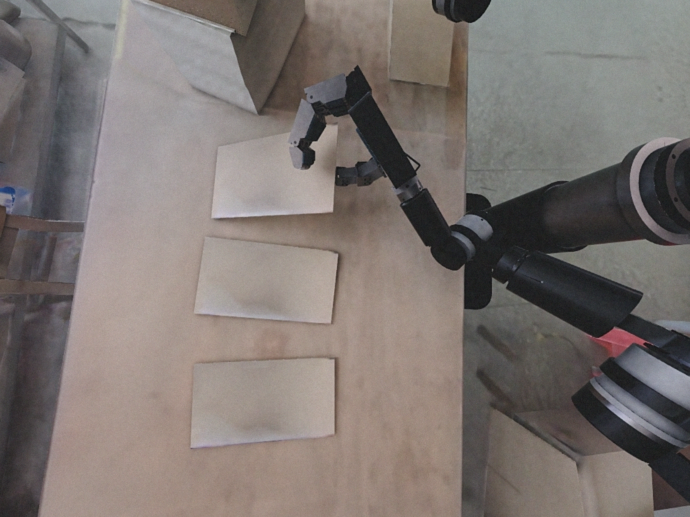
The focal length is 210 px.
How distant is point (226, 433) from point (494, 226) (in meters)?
0.70

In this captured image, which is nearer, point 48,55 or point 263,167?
point 263,167

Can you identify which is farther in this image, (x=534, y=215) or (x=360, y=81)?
(x=534, y=215)

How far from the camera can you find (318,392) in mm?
480

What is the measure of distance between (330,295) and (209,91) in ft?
1.90

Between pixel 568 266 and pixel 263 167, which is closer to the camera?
pixel 568 266

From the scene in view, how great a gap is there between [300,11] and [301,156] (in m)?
0.53

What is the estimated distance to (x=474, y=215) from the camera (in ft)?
1.23

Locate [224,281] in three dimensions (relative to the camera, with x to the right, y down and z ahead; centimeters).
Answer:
(-27.9, 5.2, 47.6)

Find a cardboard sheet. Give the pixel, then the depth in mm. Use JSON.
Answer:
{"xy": [300, 285], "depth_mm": 494}

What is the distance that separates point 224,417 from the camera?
0.46m

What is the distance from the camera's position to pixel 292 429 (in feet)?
1.54

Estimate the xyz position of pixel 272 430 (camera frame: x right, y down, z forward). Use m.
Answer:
(-0.164, 0.390, 0.464)

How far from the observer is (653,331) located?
0.22 m

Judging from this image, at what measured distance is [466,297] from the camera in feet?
3.19

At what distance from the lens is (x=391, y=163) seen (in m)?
0.28

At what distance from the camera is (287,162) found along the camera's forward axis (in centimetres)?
42.6

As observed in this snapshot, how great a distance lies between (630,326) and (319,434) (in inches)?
22.04
